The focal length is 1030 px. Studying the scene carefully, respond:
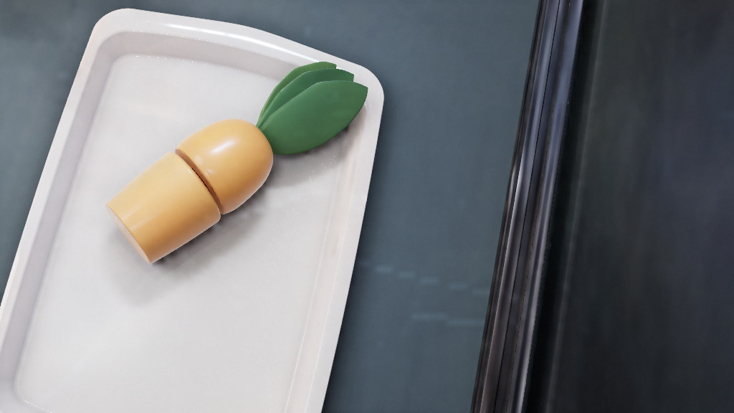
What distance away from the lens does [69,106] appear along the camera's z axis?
1.624 feet

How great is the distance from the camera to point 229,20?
0.54 metres

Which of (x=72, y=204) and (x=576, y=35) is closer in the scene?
(x=72, y=204)

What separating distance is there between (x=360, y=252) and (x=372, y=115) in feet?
0.23

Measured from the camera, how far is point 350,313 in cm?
49.8

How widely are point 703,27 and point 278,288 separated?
227mm

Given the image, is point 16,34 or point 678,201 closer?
point 678,201

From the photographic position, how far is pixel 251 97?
0.52 m

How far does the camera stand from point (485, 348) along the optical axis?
49.7 cm

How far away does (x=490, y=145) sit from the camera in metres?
0.54

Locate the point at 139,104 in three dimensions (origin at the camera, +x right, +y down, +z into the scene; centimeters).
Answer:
(-11.3, -5.1, 51.2)

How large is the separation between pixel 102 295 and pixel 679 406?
271 millimetres

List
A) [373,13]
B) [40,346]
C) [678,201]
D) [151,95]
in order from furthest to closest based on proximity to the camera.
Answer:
[373,13] → [151,95] → [40,346] → [678,201]

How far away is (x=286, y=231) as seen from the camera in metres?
0.50

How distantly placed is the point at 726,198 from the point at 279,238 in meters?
0.23

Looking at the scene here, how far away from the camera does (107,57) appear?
0.51m

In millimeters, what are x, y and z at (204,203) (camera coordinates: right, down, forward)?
(-73, -1, 466)
